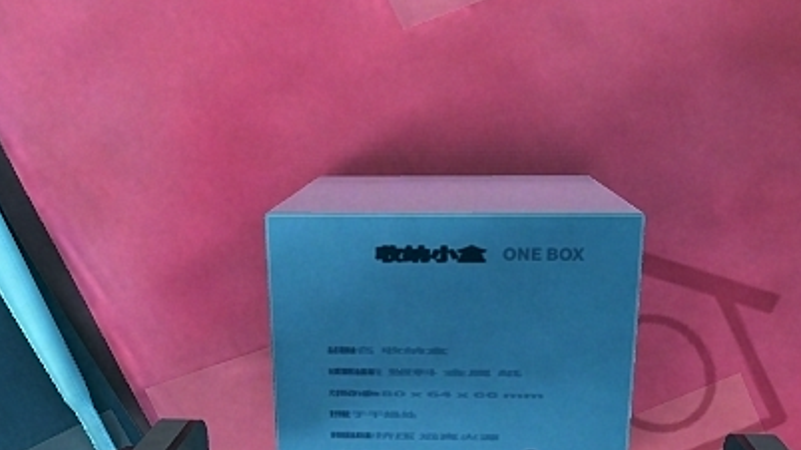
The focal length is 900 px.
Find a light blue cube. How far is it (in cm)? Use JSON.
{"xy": [463, 425], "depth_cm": 17.8}
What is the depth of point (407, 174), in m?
0.234
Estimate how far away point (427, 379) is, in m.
0.175
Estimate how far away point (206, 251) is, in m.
0.245
